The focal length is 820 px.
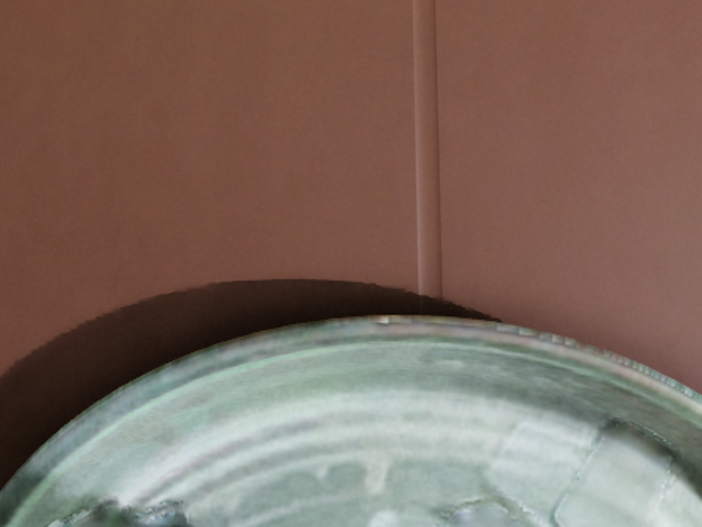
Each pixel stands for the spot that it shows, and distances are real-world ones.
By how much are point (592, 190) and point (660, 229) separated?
0.022m

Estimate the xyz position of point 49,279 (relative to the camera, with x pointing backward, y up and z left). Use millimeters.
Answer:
(-225, -4, 87)

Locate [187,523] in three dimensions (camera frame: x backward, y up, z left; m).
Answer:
(-0.216, -0.071, 0.046)

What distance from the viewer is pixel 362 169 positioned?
21.9cm

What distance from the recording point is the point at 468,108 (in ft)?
0.712

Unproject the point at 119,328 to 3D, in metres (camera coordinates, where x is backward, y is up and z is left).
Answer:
(-0.222, -0.017, 0.065)

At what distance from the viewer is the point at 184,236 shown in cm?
22.2

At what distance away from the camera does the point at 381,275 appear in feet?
0.710

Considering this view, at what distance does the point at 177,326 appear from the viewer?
221 mm

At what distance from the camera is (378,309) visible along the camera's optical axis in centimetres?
21.6

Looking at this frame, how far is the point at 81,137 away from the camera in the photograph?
226mm

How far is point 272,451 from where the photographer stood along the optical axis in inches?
8.47

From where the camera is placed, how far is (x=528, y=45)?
0.710ft
